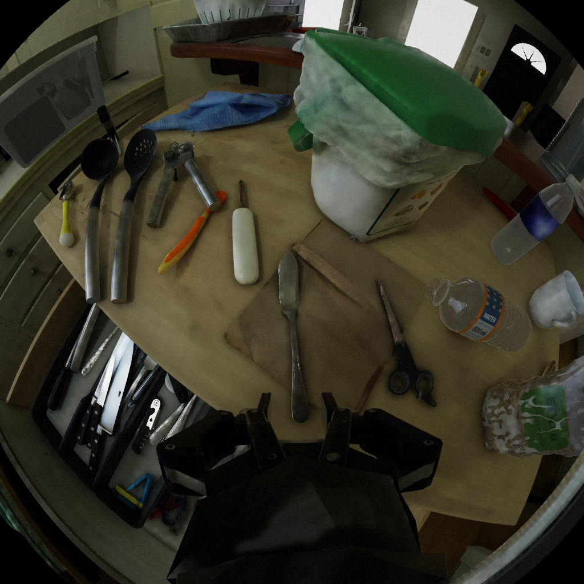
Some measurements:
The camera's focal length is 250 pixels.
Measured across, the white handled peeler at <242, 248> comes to 0.028 m.
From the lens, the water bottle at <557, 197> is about 0.201 m away.
